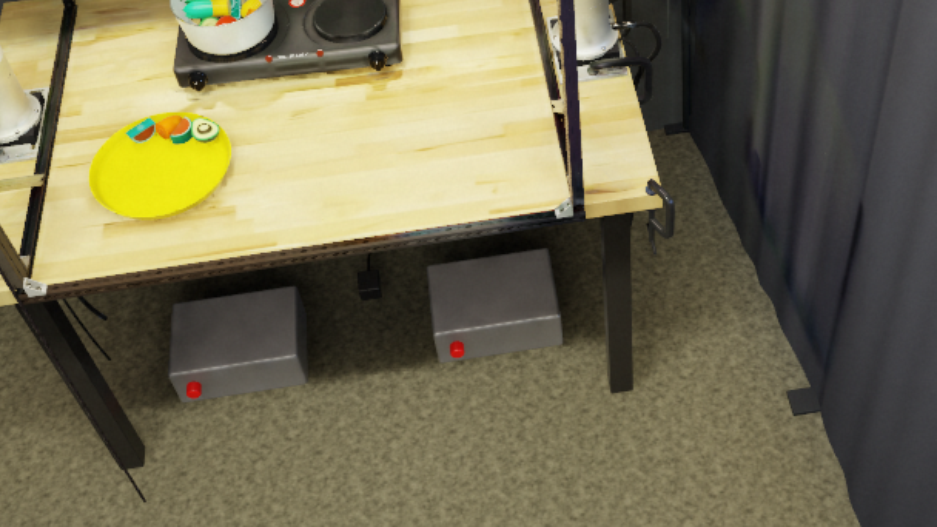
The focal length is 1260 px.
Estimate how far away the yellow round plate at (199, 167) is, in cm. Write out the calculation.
Real size: about 24.3 cm
Edge pixels: (91, 162), (223, 178)
Size in the image = sqrt((223 - 91)^2 + (178 - 162)^2) = 133 px
Depth = focal length * real size / size in the image = 1260 * 24.3 / 133 = 230.2 cm
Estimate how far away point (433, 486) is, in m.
2.643
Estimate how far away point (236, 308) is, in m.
2.831
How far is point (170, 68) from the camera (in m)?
2.412
